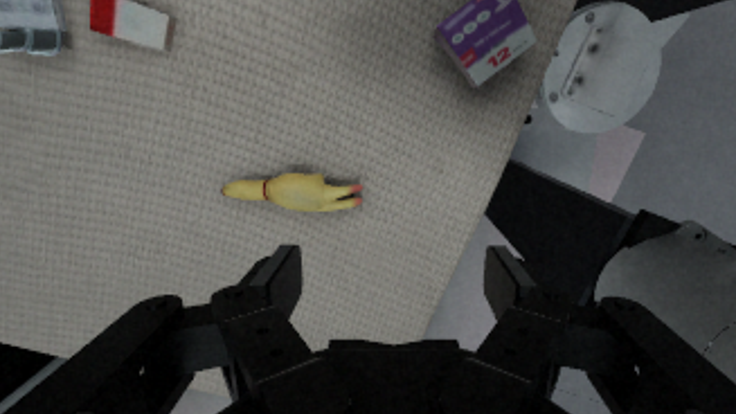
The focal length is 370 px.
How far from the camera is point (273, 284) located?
0.392ft

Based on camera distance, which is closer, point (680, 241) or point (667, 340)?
point (667, 340)

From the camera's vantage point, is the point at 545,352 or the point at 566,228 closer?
the point at 545,352

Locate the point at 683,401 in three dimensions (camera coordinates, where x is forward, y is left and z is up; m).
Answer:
(0.065, -0.062, -0.038)

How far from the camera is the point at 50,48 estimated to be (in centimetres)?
37.9

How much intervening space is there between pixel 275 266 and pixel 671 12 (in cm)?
87.8

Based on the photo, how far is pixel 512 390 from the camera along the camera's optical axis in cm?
5.9

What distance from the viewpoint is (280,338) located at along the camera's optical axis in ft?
0.262

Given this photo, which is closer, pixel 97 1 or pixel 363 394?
pixel 363 394

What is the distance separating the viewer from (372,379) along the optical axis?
75mm

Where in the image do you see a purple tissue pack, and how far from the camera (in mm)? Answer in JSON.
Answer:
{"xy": [482, 43], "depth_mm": 334}

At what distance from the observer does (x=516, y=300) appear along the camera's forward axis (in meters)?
0.111

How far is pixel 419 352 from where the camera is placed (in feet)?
0.270

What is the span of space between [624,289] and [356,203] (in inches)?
12.50

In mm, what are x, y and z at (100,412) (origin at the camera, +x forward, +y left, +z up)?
(76, 51, -40)

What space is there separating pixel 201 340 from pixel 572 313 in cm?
10.4

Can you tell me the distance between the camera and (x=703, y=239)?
1.302 feet

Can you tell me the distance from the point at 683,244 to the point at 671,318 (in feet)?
0.325

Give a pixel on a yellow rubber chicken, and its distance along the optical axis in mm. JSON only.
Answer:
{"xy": [291, 194], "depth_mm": 389}
